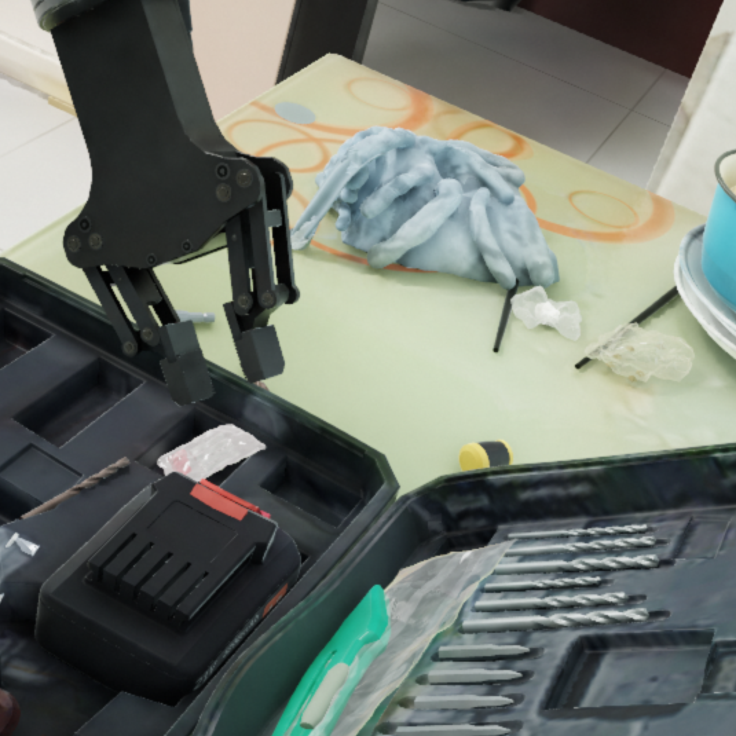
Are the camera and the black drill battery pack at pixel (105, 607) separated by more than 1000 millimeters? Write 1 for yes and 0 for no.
0

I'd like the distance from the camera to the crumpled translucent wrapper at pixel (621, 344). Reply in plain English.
Approximately 886 millimeters.

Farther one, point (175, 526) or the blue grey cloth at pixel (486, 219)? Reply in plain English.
I think the blue grey cloth at pixel (486, 219).

